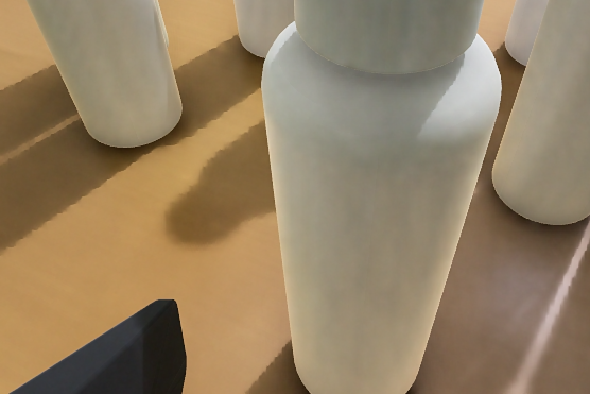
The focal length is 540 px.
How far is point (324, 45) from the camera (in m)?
0.067
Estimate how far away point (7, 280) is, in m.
0.170
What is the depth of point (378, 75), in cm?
6.9
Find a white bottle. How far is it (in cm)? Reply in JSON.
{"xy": [138, 105], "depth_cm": 19.4}
